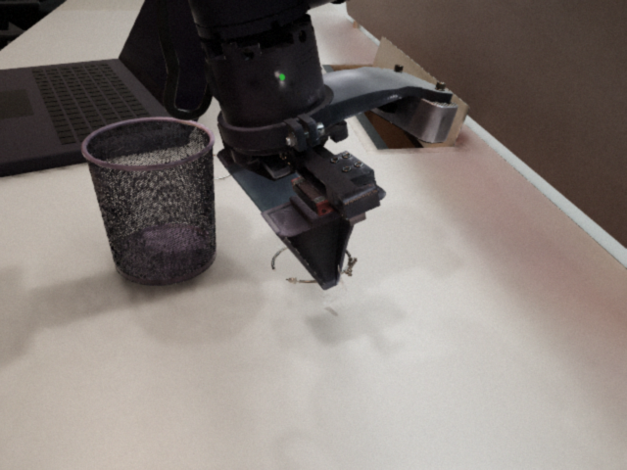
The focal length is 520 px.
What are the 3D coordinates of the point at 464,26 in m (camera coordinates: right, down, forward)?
(0.192, -0.264, 0.663)

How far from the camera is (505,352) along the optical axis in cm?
34.3

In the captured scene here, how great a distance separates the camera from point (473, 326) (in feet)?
1.19

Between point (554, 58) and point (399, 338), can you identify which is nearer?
point (399, 338)

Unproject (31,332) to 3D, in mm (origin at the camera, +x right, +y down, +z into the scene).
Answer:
(-185, 64, 345)

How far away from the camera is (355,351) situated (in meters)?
0.34

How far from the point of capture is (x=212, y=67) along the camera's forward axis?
10.16 inches

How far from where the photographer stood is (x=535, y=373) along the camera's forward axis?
0.33 meters

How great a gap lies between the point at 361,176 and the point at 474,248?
22.4cm

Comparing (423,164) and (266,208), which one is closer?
(266,208)

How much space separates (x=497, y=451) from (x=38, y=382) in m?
0.27

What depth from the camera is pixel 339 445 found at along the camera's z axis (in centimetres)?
28.1

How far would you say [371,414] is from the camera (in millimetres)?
298

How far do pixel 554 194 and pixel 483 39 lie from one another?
212 millimetres

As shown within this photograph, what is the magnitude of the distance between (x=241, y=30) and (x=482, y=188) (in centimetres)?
37.0

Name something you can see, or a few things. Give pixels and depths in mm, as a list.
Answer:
- mesh pen pot (152, 264): 377 mm

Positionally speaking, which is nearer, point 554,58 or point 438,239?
point 438,239

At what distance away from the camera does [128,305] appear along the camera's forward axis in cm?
37.1
